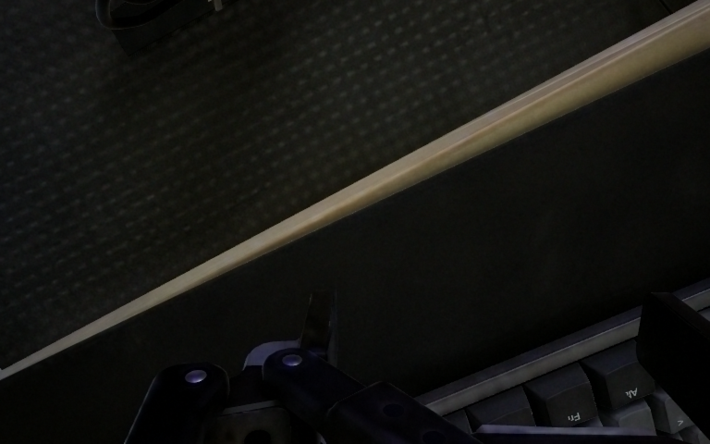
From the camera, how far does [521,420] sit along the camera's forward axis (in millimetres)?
196

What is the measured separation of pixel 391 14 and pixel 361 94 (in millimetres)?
144

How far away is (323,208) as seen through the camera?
0.212 meters

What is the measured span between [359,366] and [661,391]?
115 millimetres

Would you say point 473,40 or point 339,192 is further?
point 473,40

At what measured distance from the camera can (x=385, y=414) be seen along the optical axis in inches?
3.39

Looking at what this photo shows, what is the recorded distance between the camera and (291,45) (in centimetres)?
91.4

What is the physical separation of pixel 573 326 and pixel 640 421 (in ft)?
0.136

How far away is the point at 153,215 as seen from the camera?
94.1cm

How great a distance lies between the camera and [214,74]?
0.907 m

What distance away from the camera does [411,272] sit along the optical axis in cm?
20.9

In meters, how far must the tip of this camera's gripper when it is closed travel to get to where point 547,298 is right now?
0.064

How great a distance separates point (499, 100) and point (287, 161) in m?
0.400

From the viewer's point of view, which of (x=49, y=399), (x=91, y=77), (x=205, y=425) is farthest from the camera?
(x=91, y=77)

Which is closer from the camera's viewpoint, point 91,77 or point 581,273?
point 581,273

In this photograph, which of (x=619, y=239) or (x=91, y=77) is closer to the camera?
(x=619, y=239)

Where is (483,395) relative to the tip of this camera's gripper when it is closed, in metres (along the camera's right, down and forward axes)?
(0.010, 0.041, 0.035)

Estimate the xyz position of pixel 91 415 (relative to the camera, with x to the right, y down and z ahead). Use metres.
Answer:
(-0.099, 0.073, 0.203)

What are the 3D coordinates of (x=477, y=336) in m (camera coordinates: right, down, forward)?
(0.049, 0.046, 0.218)

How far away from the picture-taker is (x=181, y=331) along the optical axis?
20.1cm

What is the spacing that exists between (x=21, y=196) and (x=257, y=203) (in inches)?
15.34

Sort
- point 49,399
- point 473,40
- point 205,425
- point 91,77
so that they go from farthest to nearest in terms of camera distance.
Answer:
1. point 473,40
2. point 91,77
3. point 49,399
4. point 205,425

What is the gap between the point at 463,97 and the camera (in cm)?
97.0

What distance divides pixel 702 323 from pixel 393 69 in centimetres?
86.4

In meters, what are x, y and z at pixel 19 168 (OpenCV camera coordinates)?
(-0.557, -0.088, 0.897)

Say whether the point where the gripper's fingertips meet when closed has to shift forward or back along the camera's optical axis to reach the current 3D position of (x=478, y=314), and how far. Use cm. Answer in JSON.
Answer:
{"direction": "forward", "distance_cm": 4.8}

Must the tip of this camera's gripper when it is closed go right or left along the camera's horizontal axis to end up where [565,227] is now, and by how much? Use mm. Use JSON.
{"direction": "right", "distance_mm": 45}
